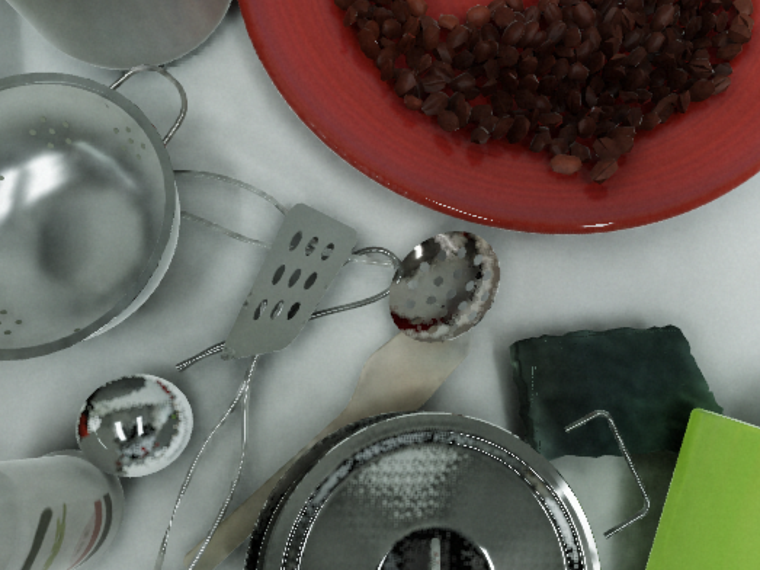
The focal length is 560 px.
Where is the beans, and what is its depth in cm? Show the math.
Pixel: (522, 38)
Endpoints: (466, 20), (562, 20)
Apparent size = 562 - 466 = 96 px
Physical size ~ 4.1 cm
Depth = focal length * physical size / apparent size = 560 * 4.1 / 96 = 23.9 cm
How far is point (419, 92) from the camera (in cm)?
22.9
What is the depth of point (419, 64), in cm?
23.6
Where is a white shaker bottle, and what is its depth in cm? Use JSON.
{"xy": [50, 511], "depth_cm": 16.6}
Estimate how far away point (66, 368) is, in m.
0.215
